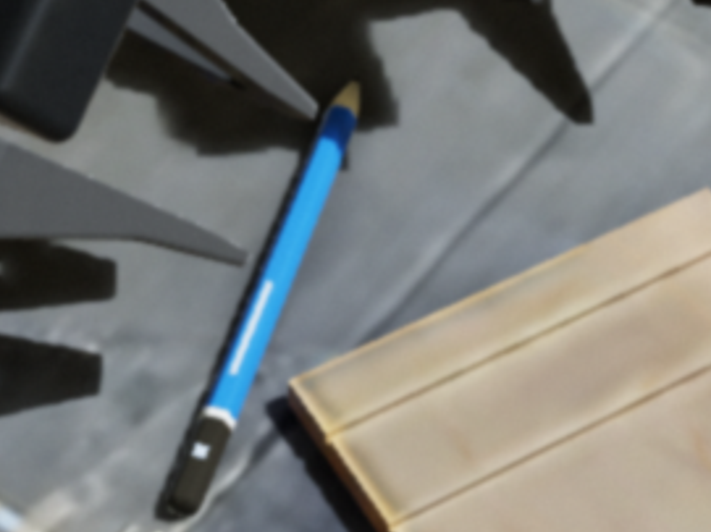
<question>distance from camera to the blue pen at <292, 221>?
A) 1217 mm
B) 292 mm
C) 596 mm</question>
<answer>C) 596 mm</answer>
<question>Tell me the distance between the camera and the surface at <245, 9>.
A) 1215 mm
B) 647 mm</question>
<answer>B) 647 mm</answer>
<question>camera to the surface at <460, 263> distance pls
A) 600 mm
B) 280 mm</question>
<answer>A) 600 mm</answer>
<question>Report the point-to-point distance between the blue pen at <292, 221> and the surface at <552, 187>.
A) 141 mm
B) 66 mm</question>
<answer>B) 66 mm</answer>
<question>what is distance of the surface at <80, 213> to the camera
A) 194 mm
B) 311 mm
C) 498 mm
D) 797 mm</question>
<answer>C) 498 mm</answer>
<question>Which one's nearer, the surface at <552, 187> or the surface at <17, 79>?
A) the surface at <17, 79>
B) the surface at <552, 187></question>
<answer>A) the surface at <17, 79></answer>
<question>Which one is deeper in the image, the surface at <3, 119> or the surface at <654, 216>?
A) the surface at <3, 119>
B) the surface at <654, 216></question>
<answer>B) the surface at <654, 216></answer>
